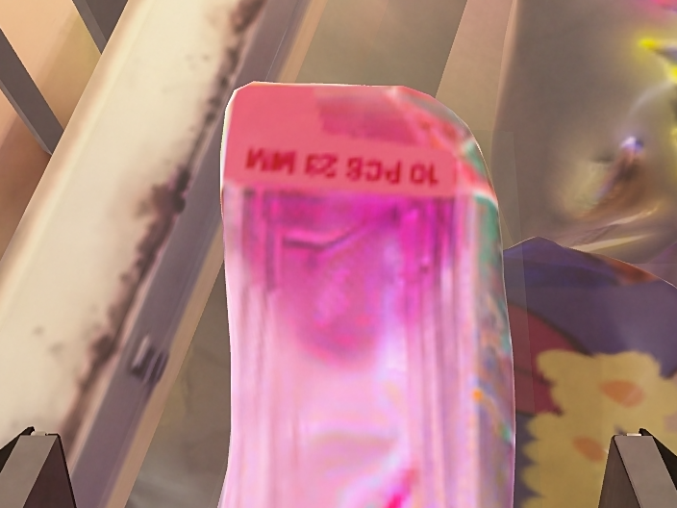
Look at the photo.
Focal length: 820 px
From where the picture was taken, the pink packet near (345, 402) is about 0.164 metres away.
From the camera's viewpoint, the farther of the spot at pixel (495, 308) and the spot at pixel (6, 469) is the spot at pixel (495, 308).
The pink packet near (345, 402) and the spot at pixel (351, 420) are 0.004 metres apart.
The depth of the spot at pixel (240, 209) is 0.180 metres.
